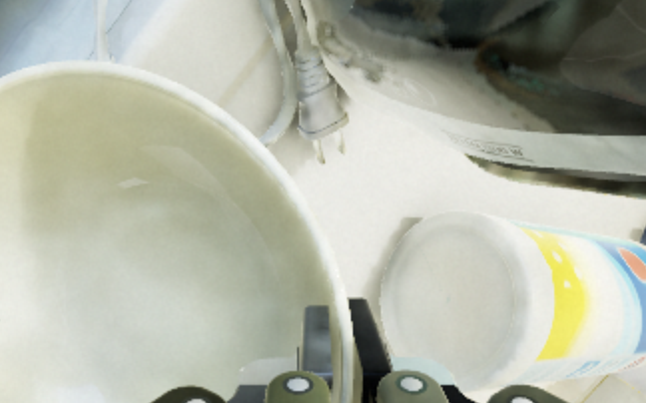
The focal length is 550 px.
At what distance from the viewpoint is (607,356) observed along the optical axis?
0.361 meters

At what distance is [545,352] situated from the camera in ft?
1.011

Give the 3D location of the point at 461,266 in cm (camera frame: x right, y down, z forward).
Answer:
(8.0, 3.9, 32.8)

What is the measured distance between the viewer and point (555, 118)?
0.509ft

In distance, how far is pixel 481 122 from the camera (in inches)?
7.26

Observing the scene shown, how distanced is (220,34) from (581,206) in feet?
1.169

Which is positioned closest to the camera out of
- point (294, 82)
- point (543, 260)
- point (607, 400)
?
point (294, 82)

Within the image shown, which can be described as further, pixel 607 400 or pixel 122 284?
pixel 607 400

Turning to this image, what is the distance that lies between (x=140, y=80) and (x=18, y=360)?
116mm

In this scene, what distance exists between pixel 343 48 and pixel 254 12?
0.048 meters

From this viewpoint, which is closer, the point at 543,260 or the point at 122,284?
the point at 122,284

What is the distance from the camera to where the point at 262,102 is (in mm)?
267

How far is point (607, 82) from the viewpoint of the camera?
0.136m

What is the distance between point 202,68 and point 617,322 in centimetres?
28.9

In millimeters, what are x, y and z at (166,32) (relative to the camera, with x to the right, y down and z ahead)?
(-64, -66, 227)

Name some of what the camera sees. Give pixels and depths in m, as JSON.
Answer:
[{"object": "iron power cord", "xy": [270, 6], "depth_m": 0.240}, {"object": "wipes canister", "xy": [469, 264], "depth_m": 0.324}]

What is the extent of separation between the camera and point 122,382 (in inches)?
7.37

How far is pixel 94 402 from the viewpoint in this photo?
0.184 meters
